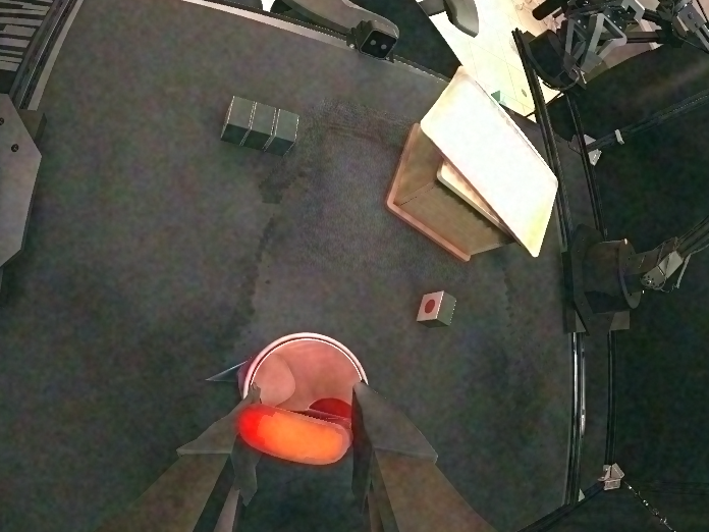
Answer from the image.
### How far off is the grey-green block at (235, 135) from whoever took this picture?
0.375 m

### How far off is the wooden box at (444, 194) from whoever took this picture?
0.420 m

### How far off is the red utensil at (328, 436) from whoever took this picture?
0.063 m

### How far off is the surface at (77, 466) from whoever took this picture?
0.260 m

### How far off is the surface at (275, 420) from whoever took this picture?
0.061 m

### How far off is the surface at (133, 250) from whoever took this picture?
0.325 m

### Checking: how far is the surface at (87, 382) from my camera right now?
0.282 m

